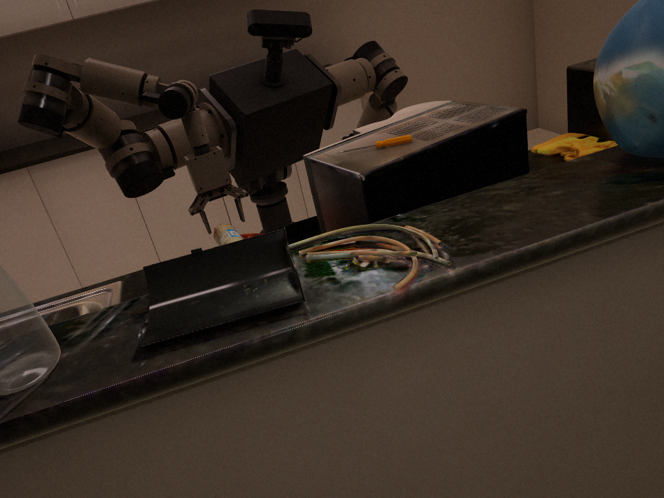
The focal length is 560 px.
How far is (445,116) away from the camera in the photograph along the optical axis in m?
1.120

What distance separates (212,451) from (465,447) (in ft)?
1.272

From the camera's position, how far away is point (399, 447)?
2.721 feet

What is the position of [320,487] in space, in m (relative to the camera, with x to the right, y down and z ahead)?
(-0.017, 0.349, 0.816)

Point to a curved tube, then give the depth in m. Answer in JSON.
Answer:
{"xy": [400, 254], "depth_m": 0.756}

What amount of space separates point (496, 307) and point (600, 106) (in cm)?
36.1

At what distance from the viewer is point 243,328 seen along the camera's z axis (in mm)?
688

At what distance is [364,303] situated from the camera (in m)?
0.685

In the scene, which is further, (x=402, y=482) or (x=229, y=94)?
(x=229, y=94)

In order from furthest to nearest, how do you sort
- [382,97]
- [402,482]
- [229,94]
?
[382,97]
[229,94]
[402,482]

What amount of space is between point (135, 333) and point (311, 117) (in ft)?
3.289

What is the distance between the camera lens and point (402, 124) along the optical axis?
1134 millimetres

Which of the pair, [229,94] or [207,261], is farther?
[229,94]

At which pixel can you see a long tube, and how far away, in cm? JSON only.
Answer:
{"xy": [376, 237], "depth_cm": 80.4}

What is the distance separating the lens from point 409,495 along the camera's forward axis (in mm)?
875

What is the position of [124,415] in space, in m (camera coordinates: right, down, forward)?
(-0.255, 0.204, 0.679)

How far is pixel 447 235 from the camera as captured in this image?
2.620ft

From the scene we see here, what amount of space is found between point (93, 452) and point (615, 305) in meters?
0.754

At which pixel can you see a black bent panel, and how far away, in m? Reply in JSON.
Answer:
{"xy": [185, 284], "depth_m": 0.801}

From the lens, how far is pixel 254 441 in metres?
0.750
